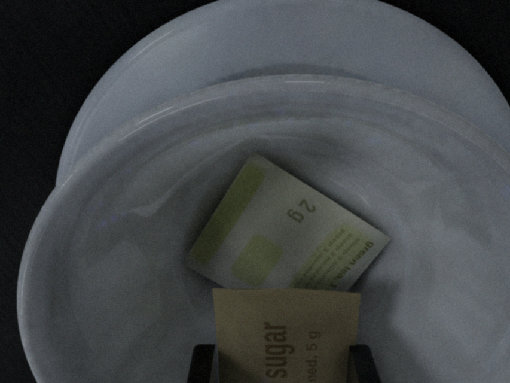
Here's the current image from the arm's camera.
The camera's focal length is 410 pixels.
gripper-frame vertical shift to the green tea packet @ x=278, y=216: 4 cm up.
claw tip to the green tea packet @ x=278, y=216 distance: 5 cm.
